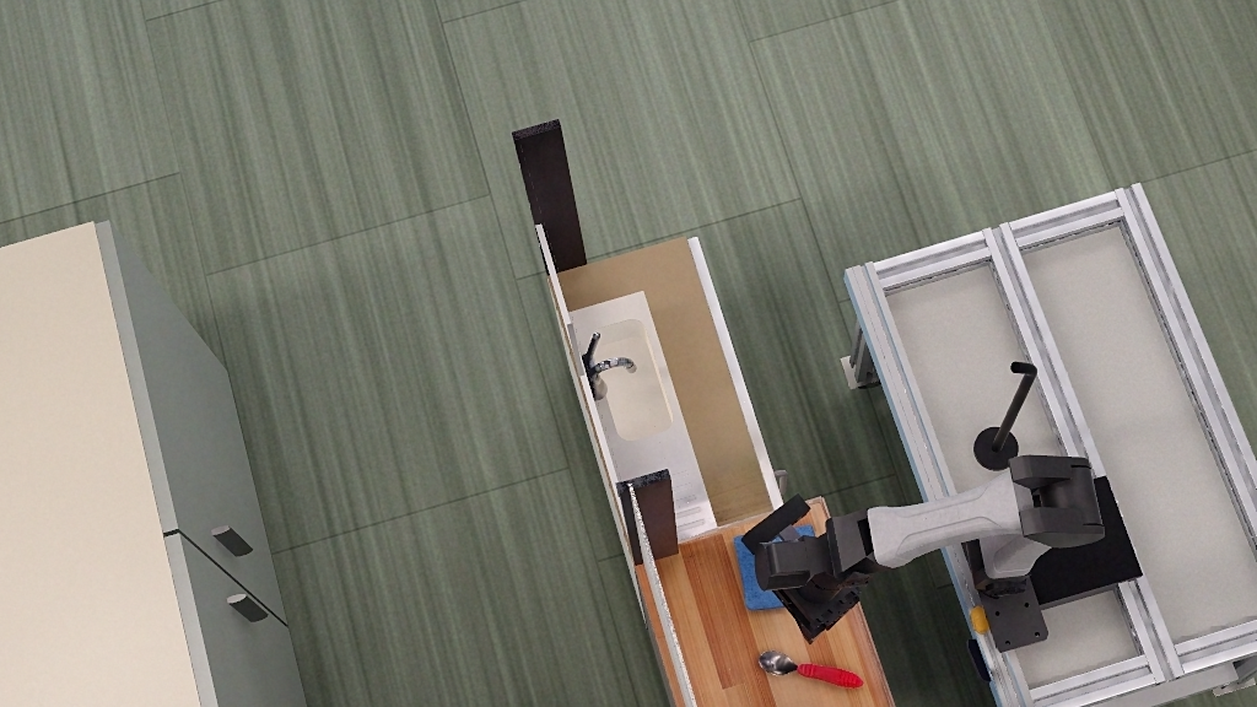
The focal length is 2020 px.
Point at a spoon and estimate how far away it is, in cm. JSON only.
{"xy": [773, 658], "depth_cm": 263.0}
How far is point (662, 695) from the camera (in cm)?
314.6
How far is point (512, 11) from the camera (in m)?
3.53
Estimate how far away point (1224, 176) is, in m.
3.37
